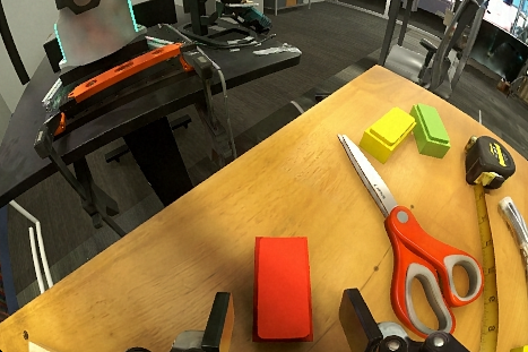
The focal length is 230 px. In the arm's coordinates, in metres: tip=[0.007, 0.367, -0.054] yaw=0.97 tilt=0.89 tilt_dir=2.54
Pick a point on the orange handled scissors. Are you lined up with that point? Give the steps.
Orange handled scissors: pixel (430, 257)
Spot straight below the gripper: (286, 300)
Offset right in the image ≈ 0.105 m
Offset up in the image ≈ 0.014 m
Image right, in the arm's axes = (cos(yaw), sin(yaw)) = (cos(0.97), sin(0.97)) = (0.565, 0.825)
Image up, in the arm's axes = (-sin(yaw), cos(yaw)) = (-0.825, 0.565)
Move = offset right · image right + offset up · image up = 0.105 · (0.565, 0.825) + 0.014 · (-0.825, 0.565) = (0.048, 0.095) m
Goal = tip + move = (0.007, 0.367) + (0.048, 0.095) = (0.055, 0.462) m
Length of the move = √(0.048² + 0.095²) = 0.106 m
Lined up (within 0.02 m)? 0.106 ≥ 0.02, so no
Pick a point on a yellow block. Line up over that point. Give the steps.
Yellow block: pixel (390, 131)
Spot straight below the gripper: (286, 300)
Offset right in the image ≈ 0.103 m
Offset up in the image ≈ 0.128 m
Image right, in the arm's axes = (cos(yaw), sin(yaw)) = (cos(0.97), sin(0.97)) = (0.565, 0.825)
Image up, in the arm's axes = (-sin(yaw), cos(yaw)) = (-0.825, 0.565)
Move = offset right · image right + offset up · image up = 0.103 · (0.565, 0.825) + 0.128 · (-0.825, 0.565) = (-0.047, 0.157) m
Goal = tip + move = (0.007, 0.367) + (-0.047, 0.157) = (-0.040, 0.524) m
Length of the move = √((-0.047)² + 0.157²) = 0.164 m
Lined up before the move (within 0.02 m)? 0.164 ≥ 0.02, so no
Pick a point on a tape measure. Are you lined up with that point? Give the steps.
Tape measure: pixel (486, 161)
Spot straight below the gripper: (286, 300)
Offset right in the image ≈ 0.202 m
Offset up in the image ≈ 0.080 m
Image right, in the arm's axes = (cos(yaw), sin(yaw)) = (cos(0.97), sin(0.97)) = (0.565, 0.825)
Image up, in the arm's axes = (-sin(yaw), cos(yaw)) = (-0.825, 0.565)
Move = offset right · image right + offset up · image up = 0.202 · (0.565, 0.825) + 0.080 · (-0.825, 0.565) = (0.048, 0.212) m
Goal = tip + move = (0.007, 0.367) + (0.048, 0.212) = (0.055, 0.579) m
Length of the move = √(0.048² + 0.212²) = 0.217 m
Lined up (within 0.02 m)? 0.217 ≥ 0.02, so no
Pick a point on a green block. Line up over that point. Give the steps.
Green block: pixel (434, 136)
Spot straight below the gripper: (286, 300)
Offset right in the image ≈ 0.156 m
Offset up in the image ≈ 0.123 m
Image right, in the arm's axes = (cos(yaw), sin(yaw)) = (cos(0.97), sin(0.97)) = (0.565, 0.825)
Image up, in the arm's axes = (-sin(yaw), cos(yaw)) = (-0.825, 0.565)
Move = offset right · image right + offset up · image up = 0.156 · (0.565, 0.825) + 0.123 · (-0.825, 0.565) = (-0.013, 0.198) m
Goal = tip + move = (0.007, 0.367) + (-0.013, 0.198) = (-0.006, 0.565) m
Length of the move = √((-0.013)² + 0.198²) = 0.198 m
Lined up before the move (within 0.02 m)? 0.198 ≥ 0.02, so no
